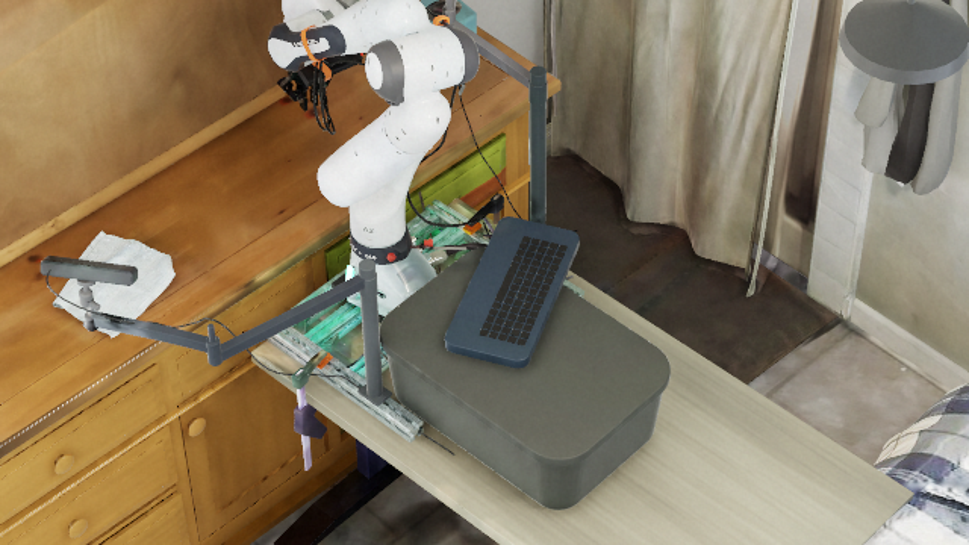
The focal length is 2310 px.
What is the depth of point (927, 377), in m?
5.63
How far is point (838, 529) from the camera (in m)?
4.37
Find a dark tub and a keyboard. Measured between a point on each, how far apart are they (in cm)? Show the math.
Dark tub: at (624, 379), depth ≈ 438.3 cm
Keyboard: at (507, 324), depth ≈ 444.8 cm
Difference across the image ≈ 24.3 cm
Depth difference = 444.8 - 438.3 = 6.5 cm
Distance = √(difference across the image² + depth difference²) = √(24.3² + 6.5²) = 25.2 cm
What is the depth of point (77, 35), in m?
4.56
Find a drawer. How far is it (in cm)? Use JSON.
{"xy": [153, 467], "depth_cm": 483.0}
